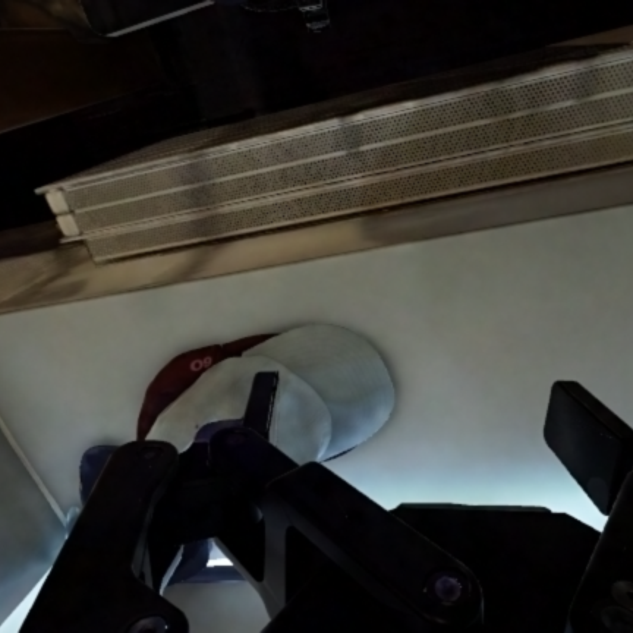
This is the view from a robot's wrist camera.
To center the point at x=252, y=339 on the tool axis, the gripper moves 10.4 centimeters to the left and 11.3 centimeters down.
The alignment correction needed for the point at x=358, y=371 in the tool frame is 1.0 centimeters to the right and 14.0 centimeters down.
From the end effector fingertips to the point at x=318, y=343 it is 34.5 centimeters.
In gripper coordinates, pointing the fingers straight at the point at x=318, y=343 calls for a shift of 3.2 centimeters to the left and 10.9 centimeters down.
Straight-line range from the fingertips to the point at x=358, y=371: 35.2 centimeters.
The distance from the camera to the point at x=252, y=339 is 53.8 centimeters.
